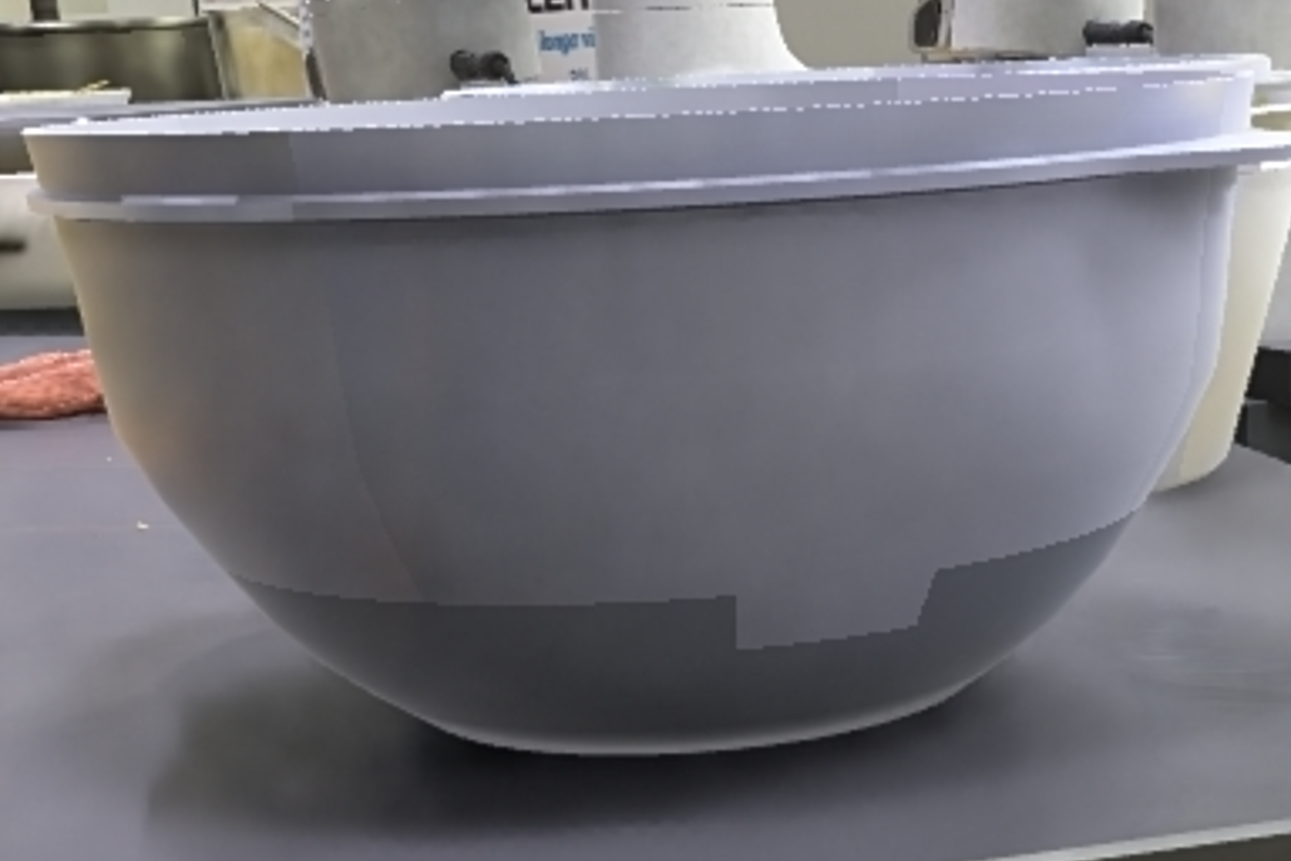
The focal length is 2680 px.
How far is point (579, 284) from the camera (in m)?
0.460
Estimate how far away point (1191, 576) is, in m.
0.696
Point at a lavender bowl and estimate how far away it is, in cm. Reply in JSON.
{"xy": [522, 338], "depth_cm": 46.4}
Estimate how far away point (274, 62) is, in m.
1.949
